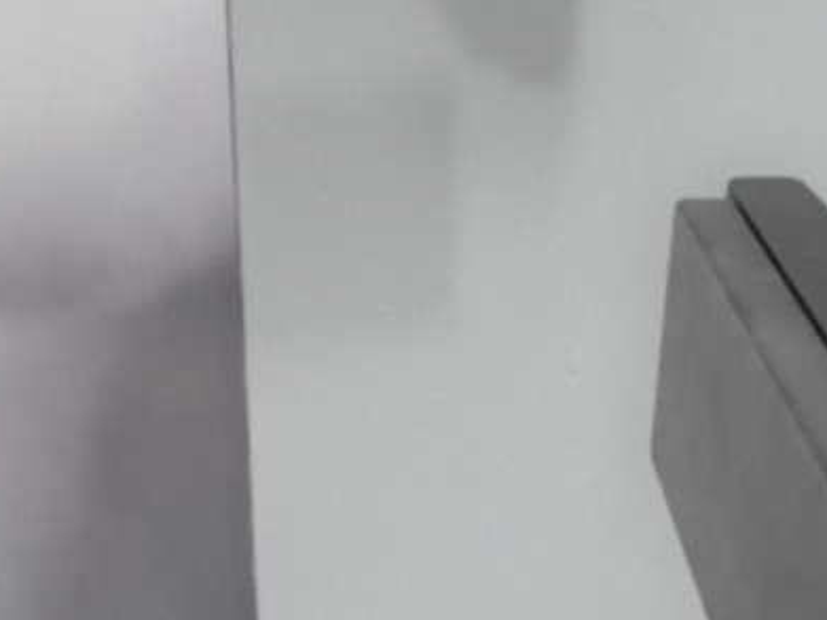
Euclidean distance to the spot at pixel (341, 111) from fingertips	1.0 in
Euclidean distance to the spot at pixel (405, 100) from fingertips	1.1 in
